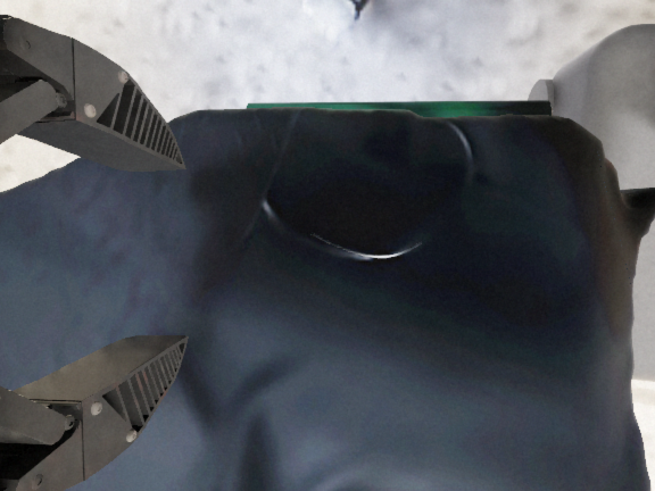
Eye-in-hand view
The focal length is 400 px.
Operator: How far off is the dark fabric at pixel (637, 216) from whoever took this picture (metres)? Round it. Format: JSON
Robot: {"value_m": 0.23}
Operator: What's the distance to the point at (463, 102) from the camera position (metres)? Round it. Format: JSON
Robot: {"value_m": 0.23}
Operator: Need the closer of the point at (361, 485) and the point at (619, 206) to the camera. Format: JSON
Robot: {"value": "point at (361, 485)"}
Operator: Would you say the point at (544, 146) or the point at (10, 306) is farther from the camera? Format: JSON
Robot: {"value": "point at (10, 306)"}
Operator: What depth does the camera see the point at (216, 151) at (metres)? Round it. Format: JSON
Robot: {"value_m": 0.21}
